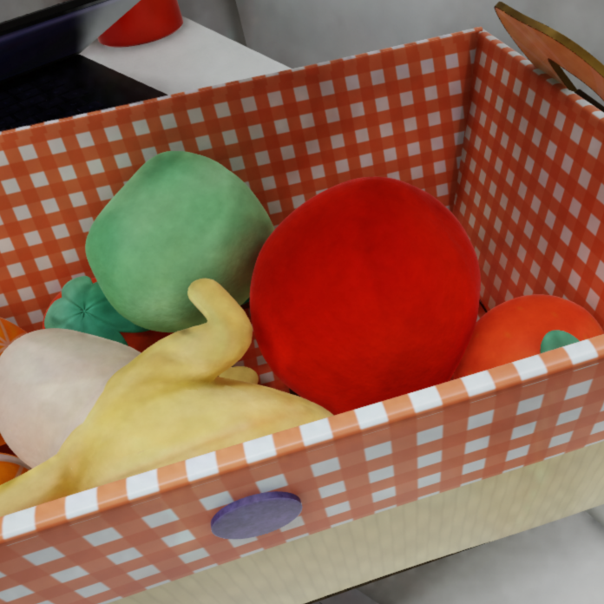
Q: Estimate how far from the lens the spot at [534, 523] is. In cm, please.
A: 19.6
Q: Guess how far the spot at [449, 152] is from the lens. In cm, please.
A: 28.0
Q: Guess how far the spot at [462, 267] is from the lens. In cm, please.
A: 18.6
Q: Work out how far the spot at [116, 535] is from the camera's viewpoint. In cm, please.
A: 12.6
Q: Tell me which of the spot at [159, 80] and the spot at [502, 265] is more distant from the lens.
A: spot at [159, 80]
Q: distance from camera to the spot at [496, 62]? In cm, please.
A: 24.3
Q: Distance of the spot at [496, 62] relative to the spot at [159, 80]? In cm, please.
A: 37.2
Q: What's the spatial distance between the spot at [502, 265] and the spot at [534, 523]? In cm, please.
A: 10.0
